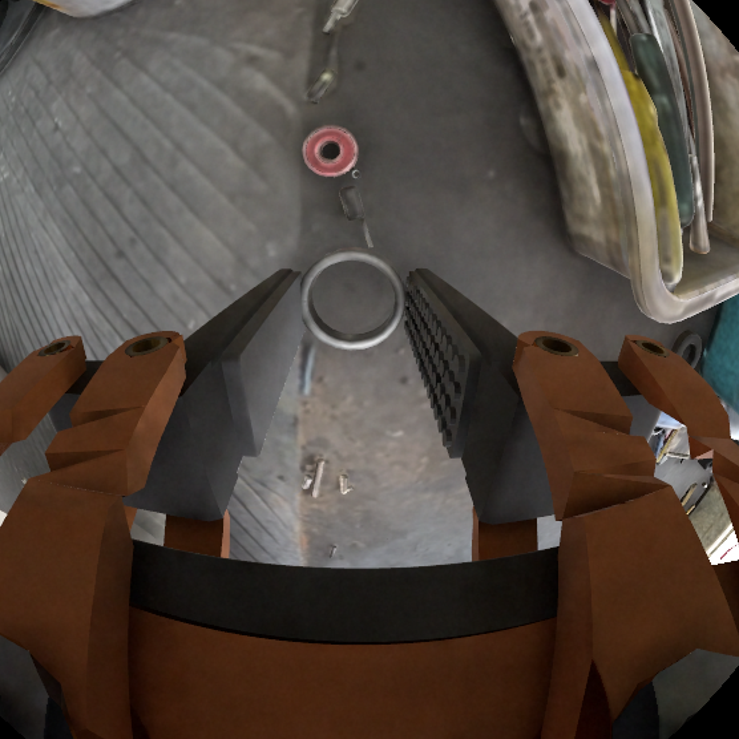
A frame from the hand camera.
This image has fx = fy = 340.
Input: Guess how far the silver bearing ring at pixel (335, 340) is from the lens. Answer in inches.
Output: 4.3in
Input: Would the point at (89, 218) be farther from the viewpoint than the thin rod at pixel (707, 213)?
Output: yes
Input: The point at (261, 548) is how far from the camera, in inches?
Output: 8.2in
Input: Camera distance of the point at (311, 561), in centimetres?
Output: 21.5cm
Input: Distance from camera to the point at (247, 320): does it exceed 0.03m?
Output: yes
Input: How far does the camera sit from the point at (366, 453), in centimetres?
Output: 16.6cm
